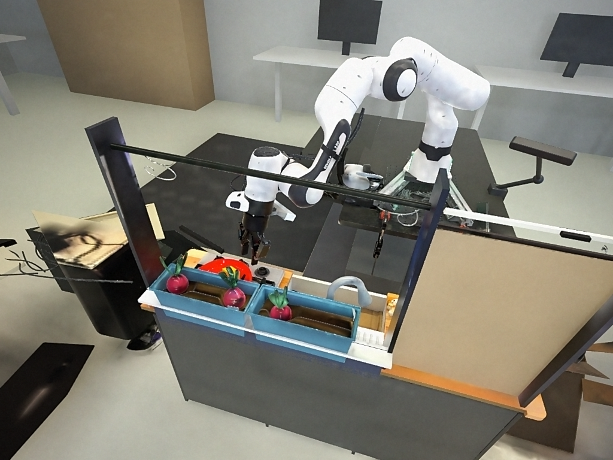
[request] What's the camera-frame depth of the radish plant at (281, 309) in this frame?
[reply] 31.2 in.
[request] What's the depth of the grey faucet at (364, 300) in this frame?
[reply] 33.6 in.
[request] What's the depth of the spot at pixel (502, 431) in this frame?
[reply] 33.9 in.
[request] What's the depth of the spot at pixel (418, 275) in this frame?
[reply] 24.8 in.
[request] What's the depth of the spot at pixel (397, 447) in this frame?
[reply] 42.0 in.
